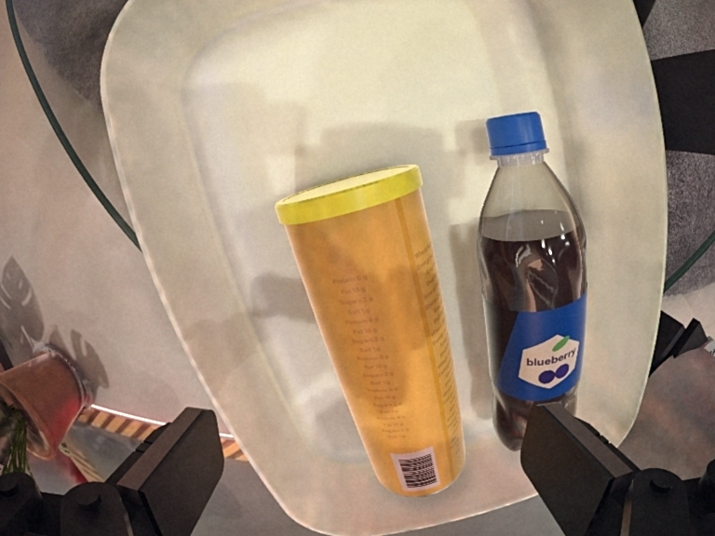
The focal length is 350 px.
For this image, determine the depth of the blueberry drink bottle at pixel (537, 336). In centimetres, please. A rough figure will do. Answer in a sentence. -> The camera sees the blueberry drink bottle at pixel (537, 336) at a depth of 16 cm.
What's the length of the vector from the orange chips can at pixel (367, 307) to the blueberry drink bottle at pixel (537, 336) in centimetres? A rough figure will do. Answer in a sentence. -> The estimated distance from the blueberry drink bottle at pixel (537, 336) to the orange chips can at pixel (367, 307) is 9 cm.
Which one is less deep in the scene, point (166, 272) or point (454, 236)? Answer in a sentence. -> Looking at point (166, 272) and point (454, 236), the camera sits closer to point (166, 272).
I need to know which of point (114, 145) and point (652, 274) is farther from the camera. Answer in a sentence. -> Given point (114, 145) and point (652, 274), the farther one from the lens is point (652, 274).
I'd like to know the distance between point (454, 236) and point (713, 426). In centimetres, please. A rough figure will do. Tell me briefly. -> As the crow flies, point (454, 236) to point (713, 426) is 30 cm.
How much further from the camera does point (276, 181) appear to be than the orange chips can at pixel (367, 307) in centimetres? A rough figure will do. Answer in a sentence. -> The difference in camera distance, point (276, 181) minus the orange chips can at pixel (367, 307), is 5 cm.
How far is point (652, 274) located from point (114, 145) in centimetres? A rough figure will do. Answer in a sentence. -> In the real scene, point (652, 274) and point (114, 145) are separated by 28 cm, point to point.
